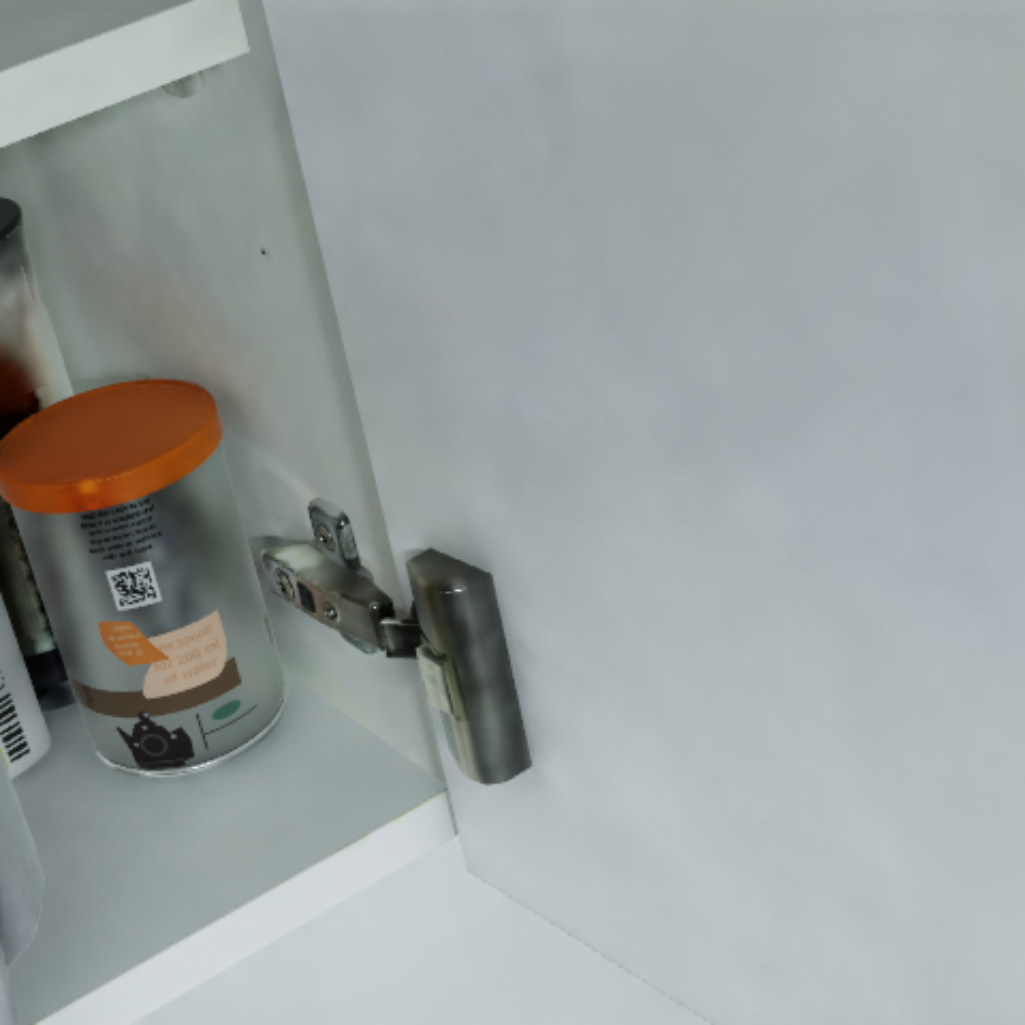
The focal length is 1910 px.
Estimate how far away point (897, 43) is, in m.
0.33
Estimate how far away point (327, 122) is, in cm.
48.7
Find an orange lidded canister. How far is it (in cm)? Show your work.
Location: (156, 581)
Opposite edges: (59, 653), (262, 591)
Span in pixels = √((262 − 59)² + (653 − 591)²) = 212 px
Real span ≈ 7.1 cm
Depth = focal length × real span ÷ span in pixels = 1910 × 7.1 ÷ 212 = 64.0 cm
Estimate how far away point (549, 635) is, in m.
0.51
